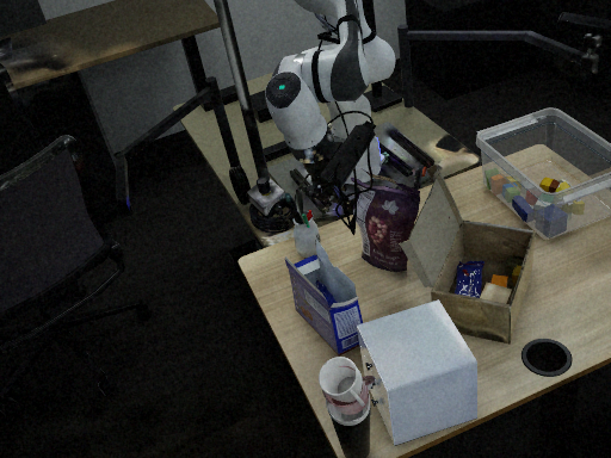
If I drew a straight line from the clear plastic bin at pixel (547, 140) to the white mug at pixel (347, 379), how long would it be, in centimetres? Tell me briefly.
The distance is about 99 cm.
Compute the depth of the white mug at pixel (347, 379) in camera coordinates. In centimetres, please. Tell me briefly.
It's 114 cm away.
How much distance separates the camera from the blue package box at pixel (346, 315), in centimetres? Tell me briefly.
Depth: 137 cm.
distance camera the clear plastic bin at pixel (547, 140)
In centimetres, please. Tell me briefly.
The depth is 180 cm.
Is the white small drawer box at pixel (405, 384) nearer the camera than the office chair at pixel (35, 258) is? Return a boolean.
true
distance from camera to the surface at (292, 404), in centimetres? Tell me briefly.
I'd estimate 241 cm.
